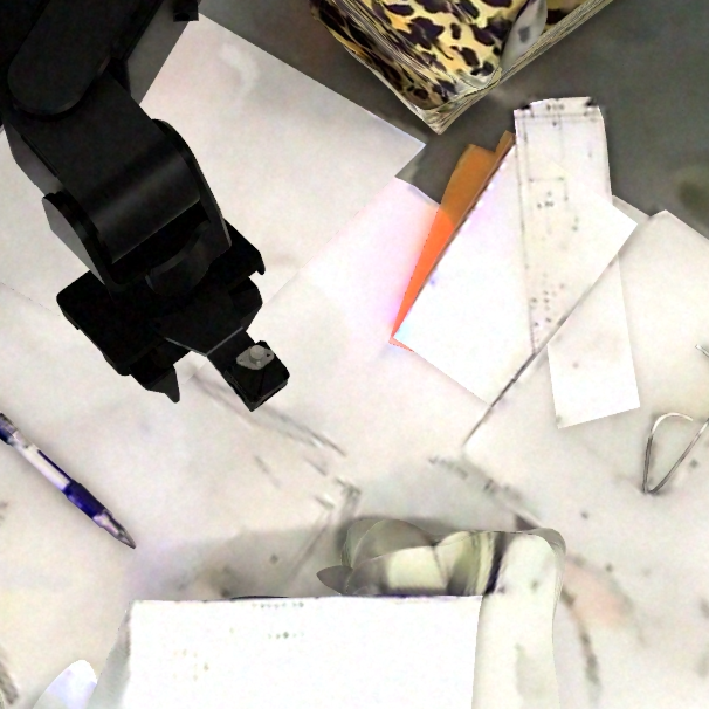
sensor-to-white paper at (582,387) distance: 1.3 m
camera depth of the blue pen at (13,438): 1.2 m
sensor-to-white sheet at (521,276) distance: 1.3 m
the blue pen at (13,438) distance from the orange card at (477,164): 0.4 m
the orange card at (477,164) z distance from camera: 1.3 m
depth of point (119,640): 1.1 m
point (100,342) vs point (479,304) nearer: point (100,342)
